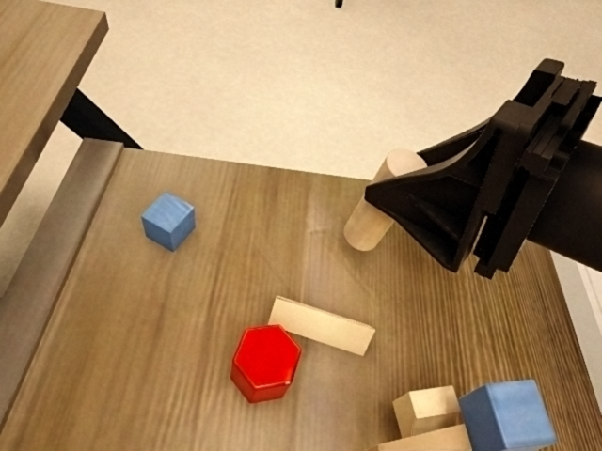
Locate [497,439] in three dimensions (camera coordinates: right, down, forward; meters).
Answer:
(0.092, 0.101, 0.200)

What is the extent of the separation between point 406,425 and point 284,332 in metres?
0.091

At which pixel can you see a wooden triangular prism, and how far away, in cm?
(320,331), 31.1 cm

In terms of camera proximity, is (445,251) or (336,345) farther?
(336,345)

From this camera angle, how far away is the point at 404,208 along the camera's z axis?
0.272m

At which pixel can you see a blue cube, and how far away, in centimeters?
(503, 412), 20.2 centimeters

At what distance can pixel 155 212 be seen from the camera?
0.319 metres

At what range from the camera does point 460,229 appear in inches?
9.45

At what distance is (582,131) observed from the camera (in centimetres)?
20.1

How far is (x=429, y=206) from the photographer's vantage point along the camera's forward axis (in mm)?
254

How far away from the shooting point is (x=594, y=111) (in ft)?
0.695

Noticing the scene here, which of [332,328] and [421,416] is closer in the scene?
[421,416]

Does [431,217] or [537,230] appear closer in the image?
[537,230]

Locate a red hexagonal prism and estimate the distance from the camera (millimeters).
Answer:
(262,374), 257 millimeters

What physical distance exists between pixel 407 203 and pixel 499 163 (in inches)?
3.17

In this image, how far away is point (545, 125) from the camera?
18.9 cm

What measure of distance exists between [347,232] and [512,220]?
148 mm

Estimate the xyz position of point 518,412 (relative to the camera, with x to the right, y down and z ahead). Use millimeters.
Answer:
(104, 90, 204)

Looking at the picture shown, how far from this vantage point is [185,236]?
341 millimetres

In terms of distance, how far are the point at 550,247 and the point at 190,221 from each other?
0.805ft
